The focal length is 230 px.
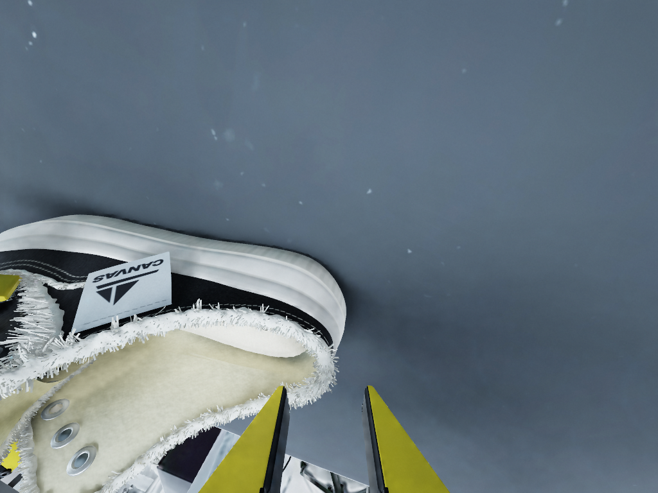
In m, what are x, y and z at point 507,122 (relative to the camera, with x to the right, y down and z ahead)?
(0.071, -0.049, 0.091)

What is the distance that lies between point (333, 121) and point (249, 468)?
0.131 meters

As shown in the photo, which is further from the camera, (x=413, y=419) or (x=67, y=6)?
(x=413, y=419)

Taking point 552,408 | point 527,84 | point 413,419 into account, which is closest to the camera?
point 527,84

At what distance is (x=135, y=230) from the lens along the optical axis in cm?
14.3

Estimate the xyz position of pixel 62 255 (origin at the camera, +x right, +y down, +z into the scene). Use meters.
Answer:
(-0.147, 0.005, 0.126)

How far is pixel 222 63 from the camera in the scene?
0.103 metres

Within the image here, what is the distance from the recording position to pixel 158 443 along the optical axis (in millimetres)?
114

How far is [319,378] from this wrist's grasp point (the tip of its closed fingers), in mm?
9

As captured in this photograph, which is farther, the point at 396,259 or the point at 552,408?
the point at 552,408

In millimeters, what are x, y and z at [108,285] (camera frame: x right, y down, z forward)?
(-98, 17, 102)

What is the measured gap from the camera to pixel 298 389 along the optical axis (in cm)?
11.9

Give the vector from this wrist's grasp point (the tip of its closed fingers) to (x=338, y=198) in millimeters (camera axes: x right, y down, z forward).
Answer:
(6, -88, 19)

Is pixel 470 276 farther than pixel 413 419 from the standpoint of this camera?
No

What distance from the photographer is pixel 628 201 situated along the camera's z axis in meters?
0.094

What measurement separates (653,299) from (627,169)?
6.8 cm

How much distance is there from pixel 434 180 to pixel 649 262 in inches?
3.95

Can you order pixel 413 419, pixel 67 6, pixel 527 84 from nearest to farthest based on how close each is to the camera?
pixel 527 84
pixel 67 6
pixel 413 419

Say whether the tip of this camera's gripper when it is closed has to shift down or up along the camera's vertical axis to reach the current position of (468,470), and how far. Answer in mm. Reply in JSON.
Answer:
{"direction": "down", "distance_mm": 129}

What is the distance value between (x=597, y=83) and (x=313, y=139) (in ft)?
0.347

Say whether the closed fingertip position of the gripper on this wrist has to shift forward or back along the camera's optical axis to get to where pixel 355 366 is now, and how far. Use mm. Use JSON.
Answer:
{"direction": "forward", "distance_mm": 71}

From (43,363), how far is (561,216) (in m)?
0.204

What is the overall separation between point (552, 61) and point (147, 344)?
264 mm

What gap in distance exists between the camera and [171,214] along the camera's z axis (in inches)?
5.73

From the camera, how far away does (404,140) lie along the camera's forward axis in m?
0.101

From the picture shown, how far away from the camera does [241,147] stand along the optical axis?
0.385 ft

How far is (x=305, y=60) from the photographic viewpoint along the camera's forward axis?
9.6 cm
